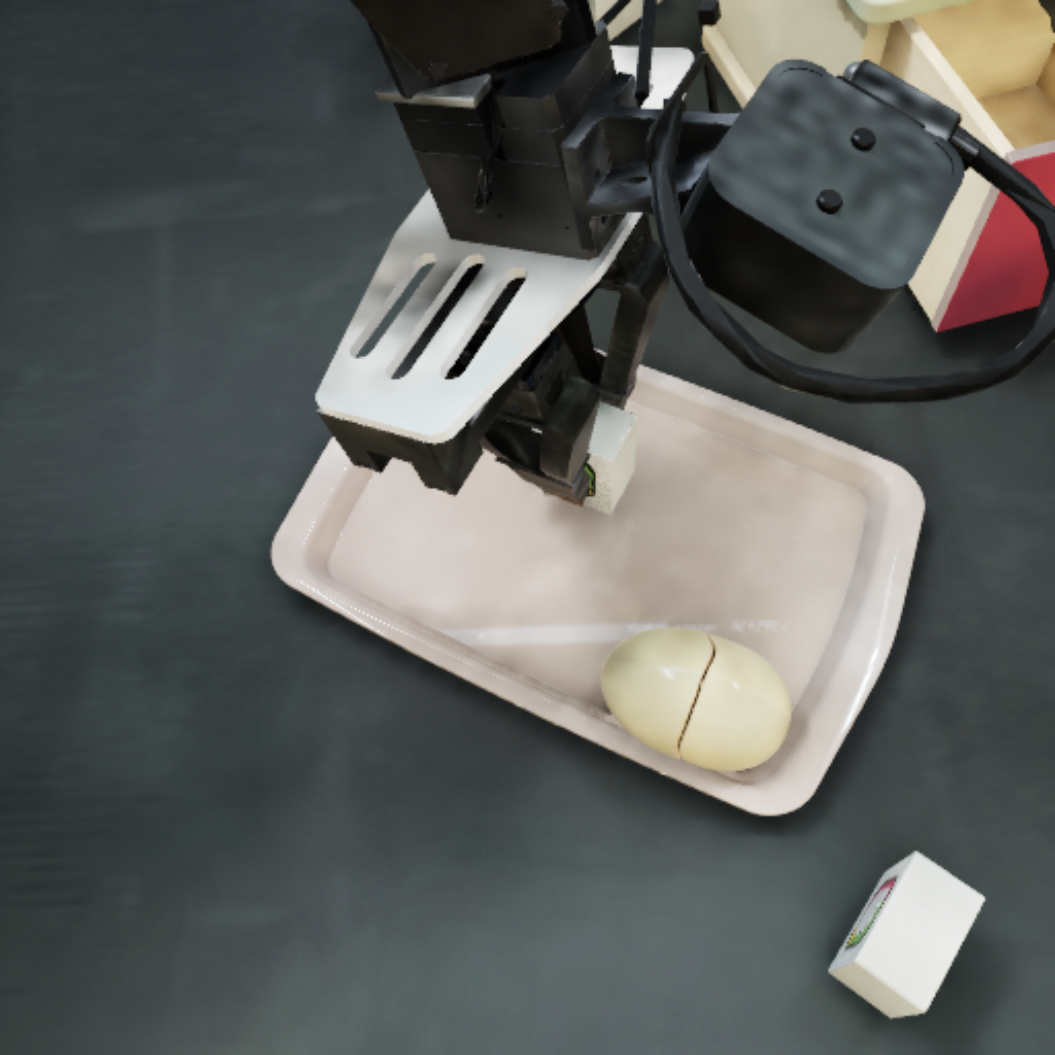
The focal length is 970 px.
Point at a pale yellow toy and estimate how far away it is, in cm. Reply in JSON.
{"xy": [728, 738], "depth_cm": 29.9}
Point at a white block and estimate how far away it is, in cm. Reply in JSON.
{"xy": [932, 913], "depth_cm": 27.2}
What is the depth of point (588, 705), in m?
0.344
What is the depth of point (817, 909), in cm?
31.0
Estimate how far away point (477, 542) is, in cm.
38.0
